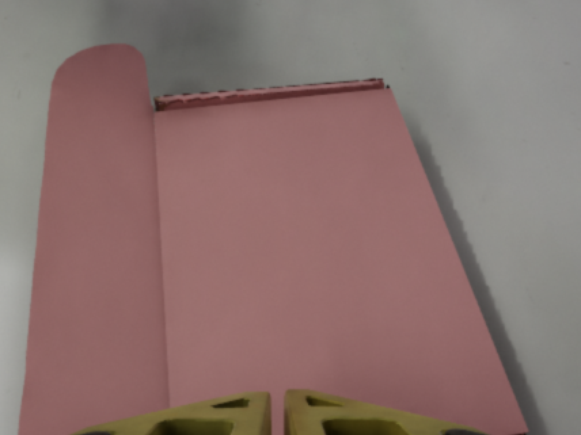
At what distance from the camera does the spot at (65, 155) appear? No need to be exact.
0.18 m, roughly.
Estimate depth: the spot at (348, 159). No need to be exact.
I'd say 0.20 m.
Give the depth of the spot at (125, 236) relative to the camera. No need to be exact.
I'd estimate 0.17 m.
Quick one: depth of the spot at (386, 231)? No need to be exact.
Looks like 0.18 m.
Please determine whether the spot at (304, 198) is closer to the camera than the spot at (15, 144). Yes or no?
Yes.
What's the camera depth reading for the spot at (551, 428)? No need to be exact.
Maybe 0.19 m.
